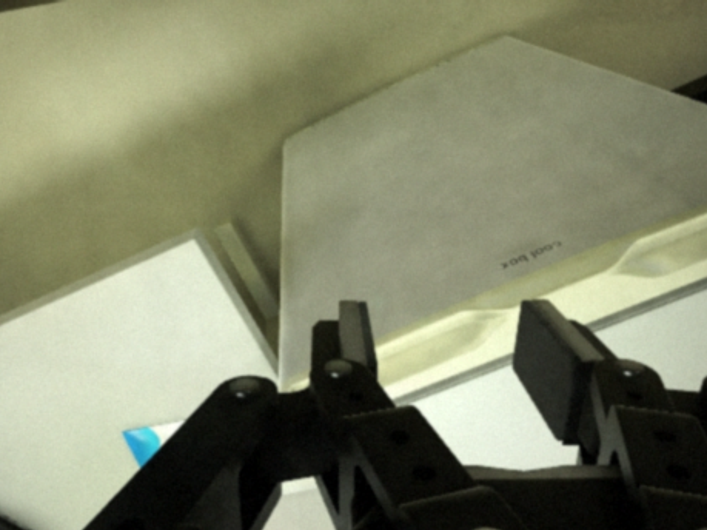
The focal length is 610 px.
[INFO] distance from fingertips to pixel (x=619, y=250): 13 in
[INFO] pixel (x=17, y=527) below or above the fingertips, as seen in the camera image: below
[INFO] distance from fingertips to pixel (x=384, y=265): 17 in
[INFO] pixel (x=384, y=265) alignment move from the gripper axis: right: 1 in, down: 5 in
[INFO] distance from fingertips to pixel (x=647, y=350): 15 in
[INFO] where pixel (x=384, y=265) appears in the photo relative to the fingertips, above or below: above
